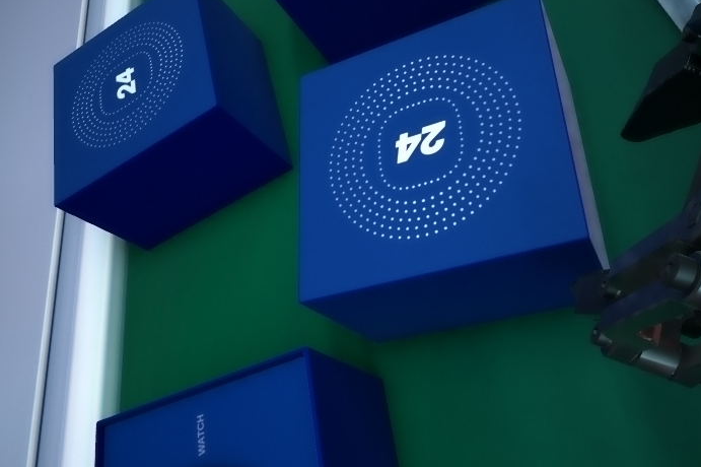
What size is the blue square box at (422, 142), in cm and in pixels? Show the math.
Real size ≈ 14.3 cm
Opposite edges: (400, 38), (463, 326)
Size in pixels = √((463 - 400)² + (326 - 38)²) = 295 px
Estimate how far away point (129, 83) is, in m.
0.391
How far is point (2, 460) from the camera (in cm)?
42.7
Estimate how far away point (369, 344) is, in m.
0.339
